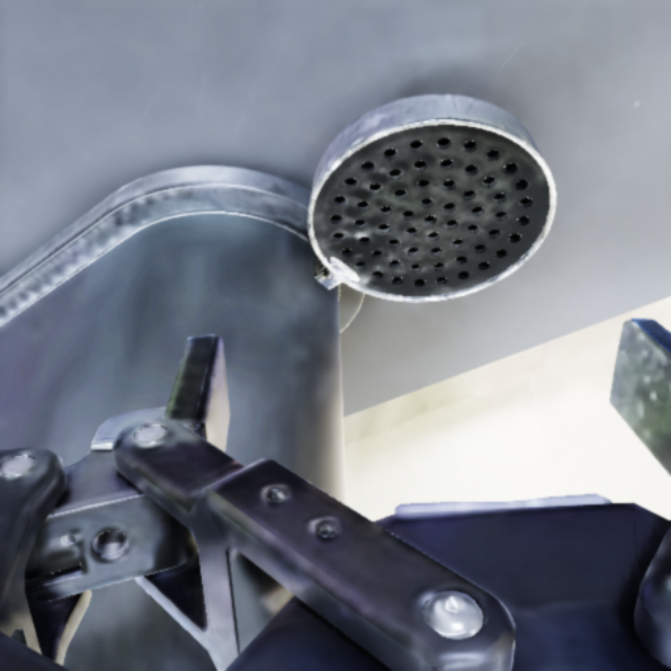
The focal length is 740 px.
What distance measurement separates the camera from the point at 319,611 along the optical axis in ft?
0.260

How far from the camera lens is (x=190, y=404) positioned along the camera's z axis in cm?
12.5

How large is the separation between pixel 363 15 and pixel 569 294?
0.182 m

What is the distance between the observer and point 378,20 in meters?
0.242

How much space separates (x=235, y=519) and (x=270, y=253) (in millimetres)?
206

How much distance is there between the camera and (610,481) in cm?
43.7

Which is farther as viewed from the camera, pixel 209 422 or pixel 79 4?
pixel 79 4

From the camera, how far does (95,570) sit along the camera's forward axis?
10.9 cm

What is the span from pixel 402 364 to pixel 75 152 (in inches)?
8.09

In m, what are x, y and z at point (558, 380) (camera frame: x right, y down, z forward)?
(0.150, 0.030, 0.495)

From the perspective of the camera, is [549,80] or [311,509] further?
[549,80]

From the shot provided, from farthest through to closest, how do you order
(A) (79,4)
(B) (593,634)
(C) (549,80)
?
1. (C) (549,80)
2. (A) (79,4)
3. (B) (593,634)

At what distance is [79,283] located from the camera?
1.017ft

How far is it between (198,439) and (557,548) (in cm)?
5.3

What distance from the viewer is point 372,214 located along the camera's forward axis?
265mm

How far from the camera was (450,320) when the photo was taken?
376 mm

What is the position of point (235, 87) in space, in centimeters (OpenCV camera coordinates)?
(-3.6, -8.8, 26.1)
